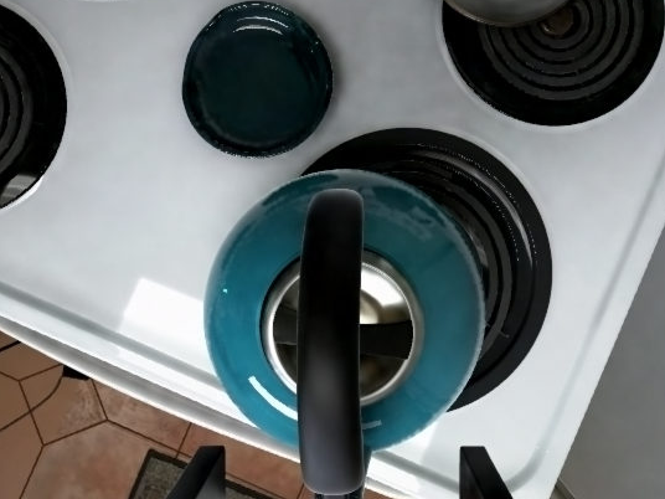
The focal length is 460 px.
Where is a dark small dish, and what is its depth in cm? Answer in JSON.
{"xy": [233, 107], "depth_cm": 39.1}
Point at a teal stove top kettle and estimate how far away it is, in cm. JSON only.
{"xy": [323, 241], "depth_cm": 21.2}
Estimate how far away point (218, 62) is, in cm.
39.2
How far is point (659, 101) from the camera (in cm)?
39.9
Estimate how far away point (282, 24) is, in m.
0.39
